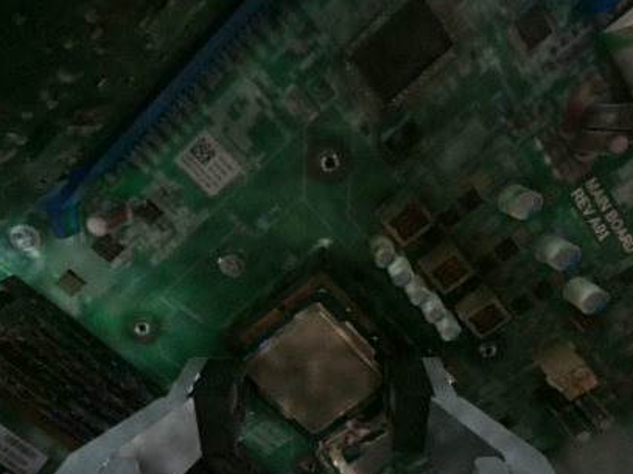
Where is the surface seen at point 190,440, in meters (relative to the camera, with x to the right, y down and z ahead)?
(-0.029, 0.049, 0.087)

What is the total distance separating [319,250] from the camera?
9.9 cm

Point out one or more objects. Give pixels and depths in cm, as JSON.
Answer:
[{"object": "cpu", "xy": [346, 375], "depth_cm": 9.9}]

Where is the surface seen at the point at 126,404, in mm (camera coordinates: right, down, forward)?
(-58, 52, 114)

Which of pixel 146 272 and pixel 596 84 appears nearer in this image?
pixel 596 84

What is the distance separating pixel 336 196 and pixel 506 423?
9.6 centimetres

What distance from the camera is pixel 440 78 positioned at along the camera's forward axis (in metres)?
0.087

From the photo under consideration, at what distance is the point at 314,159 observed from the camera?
0.094 meters

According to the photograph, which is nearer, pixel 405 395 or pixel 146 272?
pixel 405 395

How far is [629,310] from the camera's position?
103 mm

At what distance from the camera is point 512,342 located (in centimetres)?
10.9

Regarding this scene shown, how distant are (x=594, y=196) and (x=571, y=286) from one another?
0.084 feet

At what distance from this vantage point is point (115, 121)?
8.0 centimetres

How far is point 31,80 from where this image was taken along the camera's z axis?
0.052 metres

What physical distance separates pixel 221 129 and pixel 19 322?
79 millimetres

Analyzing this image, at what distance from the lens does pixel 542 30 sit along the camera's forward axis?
0.081 meters

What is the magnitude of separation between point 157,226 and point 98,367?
0.155 feet
